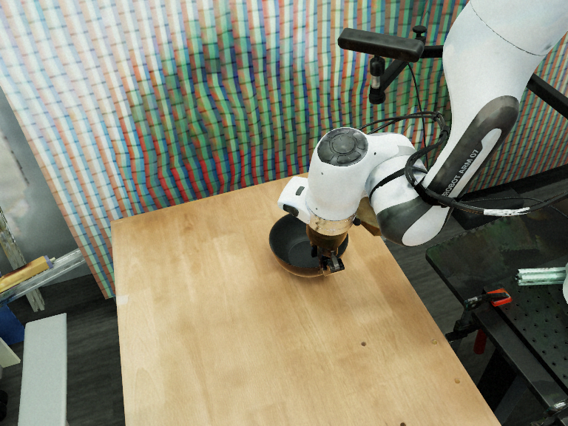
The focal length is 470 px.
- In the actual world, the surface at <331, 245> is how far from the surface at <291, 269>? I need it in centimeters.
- 17.3 centimetres
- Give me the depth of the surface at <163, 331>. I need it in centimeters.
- 94.2 centimetres
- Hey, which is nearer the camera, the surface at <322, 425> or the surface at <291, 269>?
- the surface at <322, 425>
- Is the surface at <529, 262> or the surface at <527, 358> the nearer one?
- the surface at <527, 358>
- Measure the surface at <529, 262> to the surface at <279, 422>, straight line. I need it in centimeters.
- 64.0 centimetres
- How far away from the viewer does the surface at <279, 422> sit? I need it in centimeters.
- 80.2 centimetres
